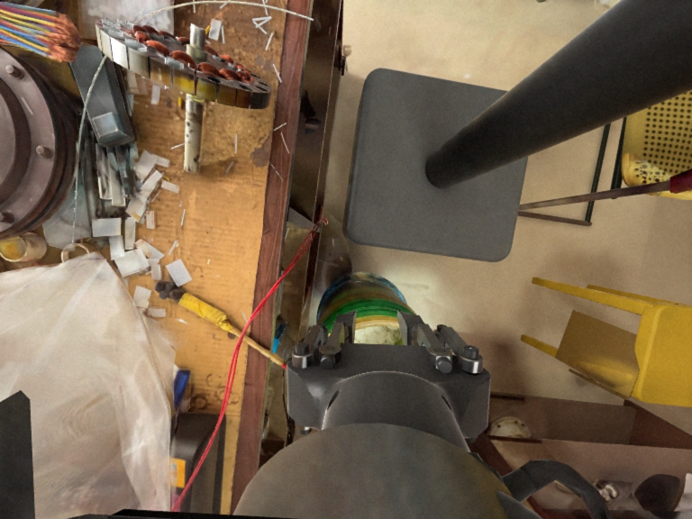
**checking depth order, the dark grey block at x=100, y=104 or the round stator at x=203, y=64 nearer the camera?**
round stator

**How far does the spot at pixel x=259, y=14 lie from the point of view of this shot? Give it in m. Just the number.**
0.29

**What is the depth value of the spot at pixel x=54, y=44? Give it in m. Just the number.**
0.23

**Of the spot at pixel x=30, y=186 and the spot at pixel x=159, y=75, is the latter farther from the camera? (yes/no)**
no

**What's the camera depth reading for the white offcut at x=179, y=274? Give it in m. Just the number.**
0.31

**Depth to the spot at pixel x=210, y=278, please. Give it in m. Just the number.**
0.31

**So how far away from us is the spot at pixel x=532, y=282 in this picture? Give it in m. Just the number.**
1.18

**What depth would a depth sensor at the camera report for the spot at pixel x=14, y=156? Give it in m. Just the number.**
0.24

